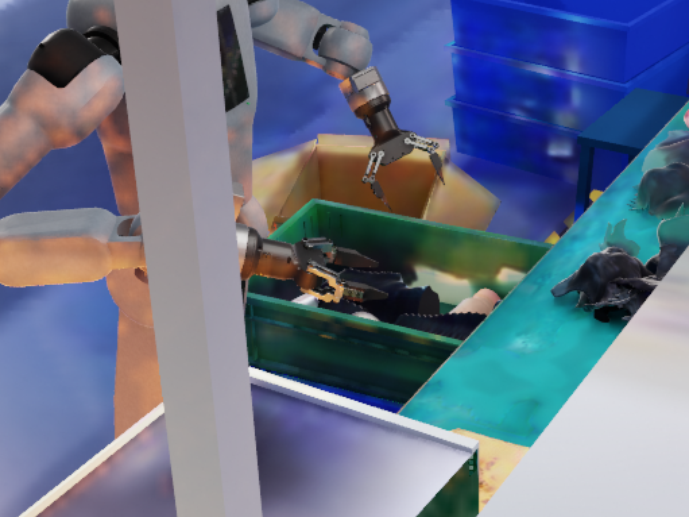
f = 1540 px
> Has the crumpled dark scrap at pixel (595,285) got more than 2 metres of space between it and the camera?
yep
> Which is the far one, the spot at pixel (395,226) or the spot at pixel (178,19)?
the spot at pixel (395,226)
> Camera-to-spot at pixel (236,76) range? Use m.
2.2 metres
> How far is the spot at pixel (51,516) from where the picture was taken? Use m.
1.4 metres
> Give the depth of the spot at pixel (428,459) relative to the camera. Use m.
1.4 metres
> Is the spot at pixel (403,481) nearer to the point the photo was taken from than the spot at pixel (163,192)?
nope
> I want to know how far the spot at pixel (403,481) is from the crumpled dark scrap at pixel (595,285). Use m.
1.0 metres
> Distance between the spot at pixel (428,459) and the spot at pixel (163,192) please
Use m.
0.7 metres
